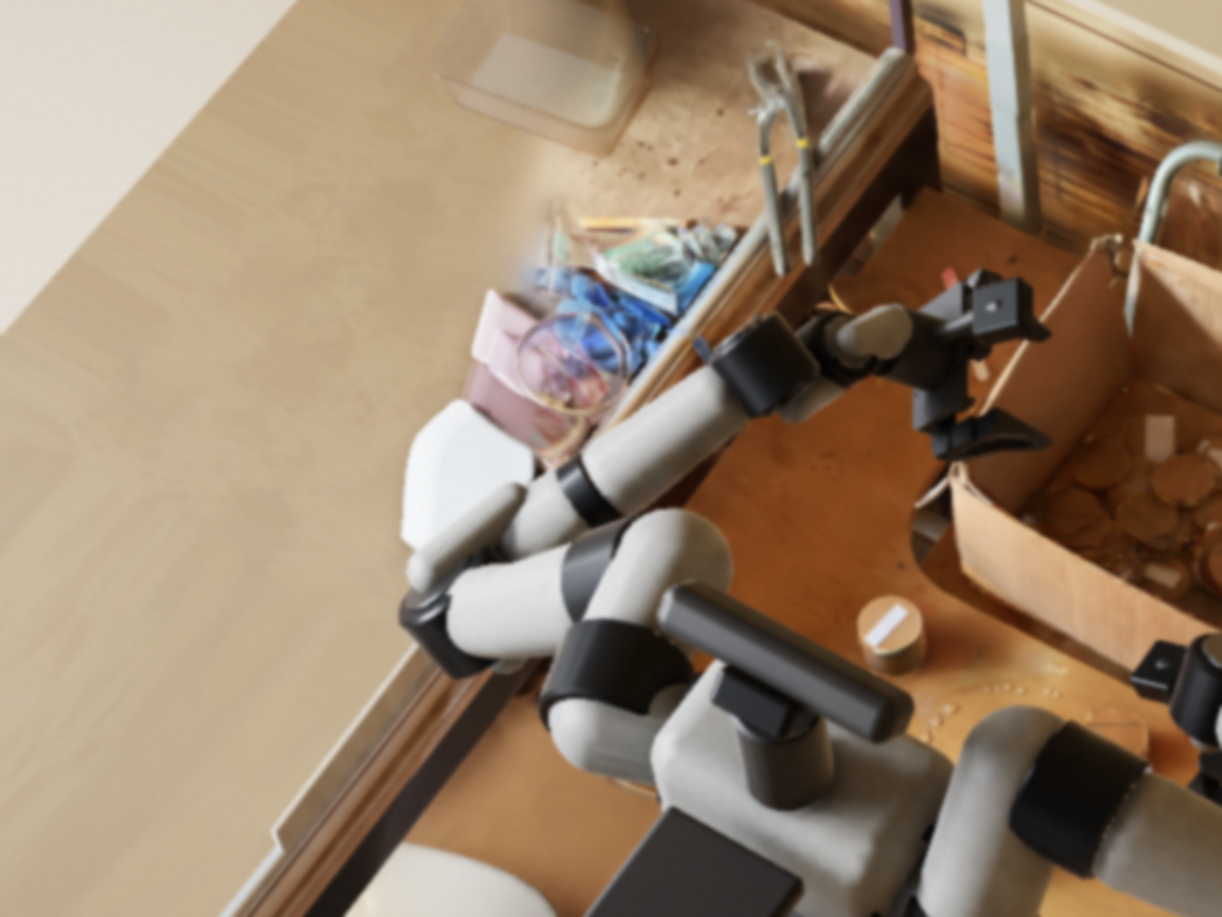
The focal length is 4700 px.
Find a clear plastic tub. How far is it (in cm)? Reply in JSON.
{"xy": [591, 84], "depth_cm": 391.1}
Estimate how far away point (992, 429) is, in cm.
349.9
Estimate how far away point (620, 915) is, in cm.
305.1
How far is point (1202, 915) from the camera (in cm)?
298.8
